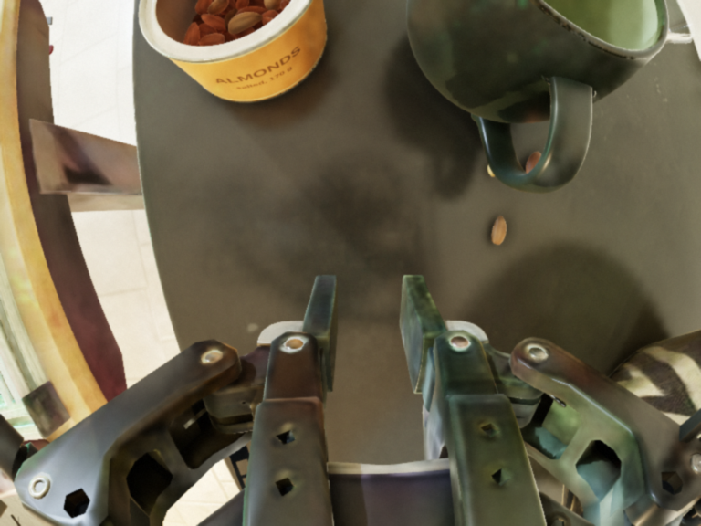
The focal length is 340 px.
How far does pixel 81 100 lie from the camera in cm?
83.3

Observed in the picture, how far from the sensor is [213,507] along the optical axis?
3.550 ft

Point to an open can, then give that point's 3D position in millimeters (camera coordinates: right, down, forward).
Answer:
(273, 60), at (-34, -90, 130)

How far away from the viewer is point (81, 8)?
2.508ft

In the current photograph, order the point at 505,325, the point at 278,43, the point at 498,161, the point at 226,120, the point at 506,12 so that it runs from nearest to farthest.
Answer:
the point at 506,12 < the point at 278,43 < the point at 498,161 < the point at 226,120 < the point at 505,325

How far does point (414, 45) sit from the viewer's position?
0.131 m

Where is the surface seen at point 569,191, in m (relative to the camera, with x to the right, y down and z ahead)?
(0.139, -0.046, 0.182)

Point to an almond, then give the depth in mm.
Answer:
(237,22), 135 mm

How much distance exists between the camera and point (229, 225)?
182 mm

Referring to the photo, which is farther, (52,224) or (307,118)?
(52,224)

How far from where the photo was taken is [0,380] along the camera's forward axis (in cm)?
16.9

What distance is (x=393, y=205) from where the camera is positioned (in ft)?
0.598

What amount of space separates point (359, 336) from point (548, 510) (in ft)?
0.522

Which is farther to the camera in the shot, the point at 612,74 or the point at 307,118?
the point at 307,118

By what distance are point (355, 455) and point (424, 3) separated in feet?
0.835

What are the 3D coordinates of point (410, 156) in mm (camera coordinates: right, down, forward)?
(33, -58, 178)

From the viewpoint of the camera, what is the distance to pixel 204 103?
0.560 feet

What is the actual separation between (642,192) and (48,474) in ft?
1.048

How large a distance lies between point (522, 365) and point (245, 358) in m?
0.065
